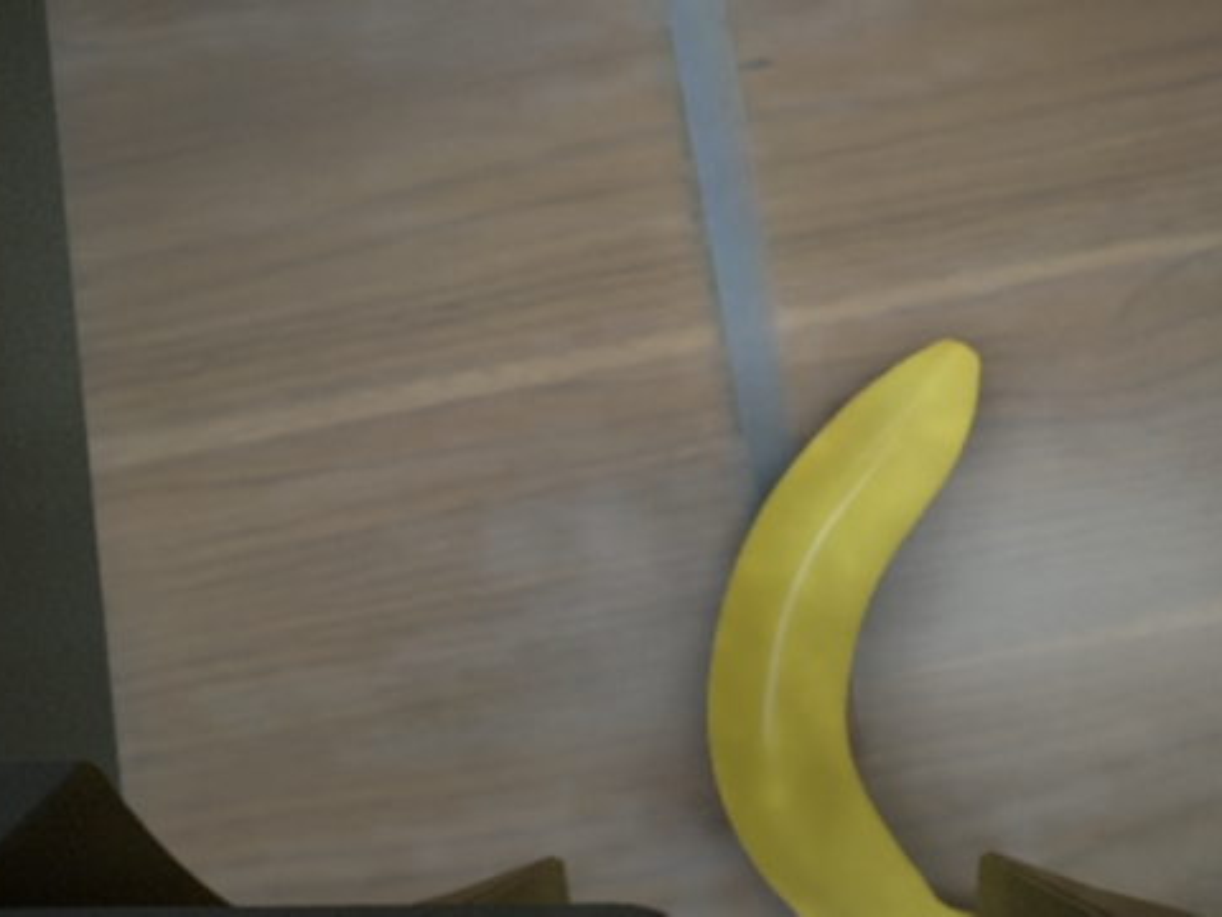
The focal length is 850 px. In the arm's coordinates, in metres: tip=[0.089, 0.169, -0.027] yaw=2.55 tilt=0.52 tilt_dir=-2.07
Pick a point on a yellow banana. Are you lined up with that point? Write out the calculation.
Yellow banana: at (899, 441)
Going straight down, the gripper lands at: (783, 779)
Gap right in the image ≈ 0.033 m
Gap up in the image ≈ 0.084 m
Image right, in the arm's axes = (cos(yaw), sin(yaw)) = (cos(2.55), sin(2.55)) = (-0.830, 0.558)
Image up, in the arm's axes = (-sin(yaw), cos(yaw)) = (-0.558, -0.830)
Move = gap right × image right + gap up × image up = 0.033 × (-0.830, 0.558) + 0.084 × (-0.558, -0.830) = (-0.074, -0.051) m
Target = tip + move = (0.089, 0.169) + (-0.074, -0.051) = (0.015, 0.118) m
Length of the move = √((-0.074)² + (-0.051)²) = 0.090 m
Lined up (within 0.02 m)? 0.090 ≥ 0.02, so no
